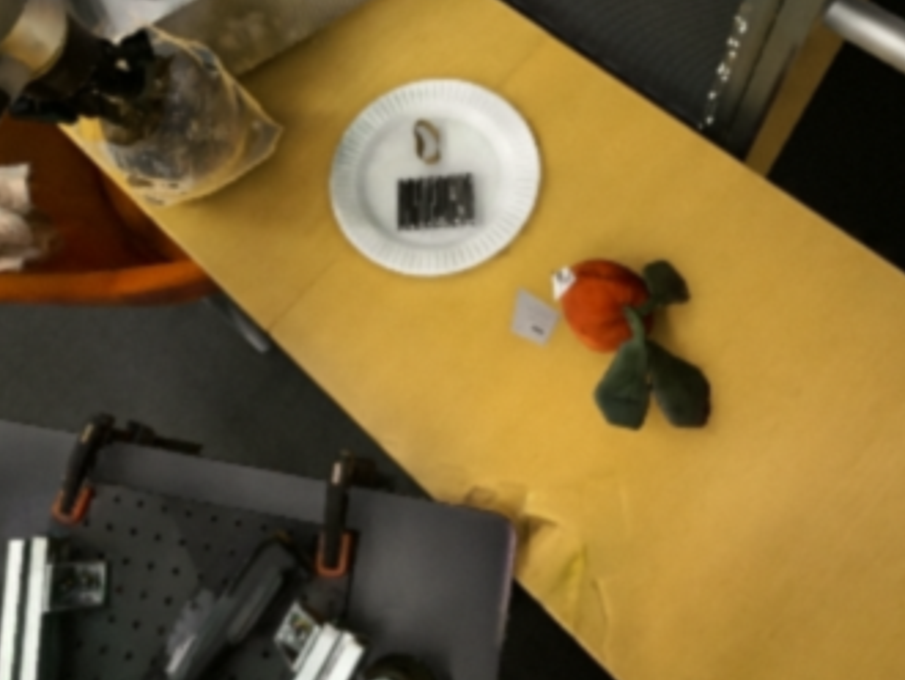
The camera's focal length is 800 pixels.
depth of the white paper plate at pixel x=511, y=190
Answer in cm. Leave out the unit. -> 84
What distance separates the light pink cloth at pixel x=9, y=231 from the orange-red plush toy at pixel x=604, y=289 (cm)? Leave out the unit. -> 69
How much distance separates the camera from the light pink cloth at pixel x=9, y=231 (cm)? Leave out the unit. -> 95
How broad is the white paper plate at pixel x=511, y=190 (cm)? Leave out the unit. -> 23
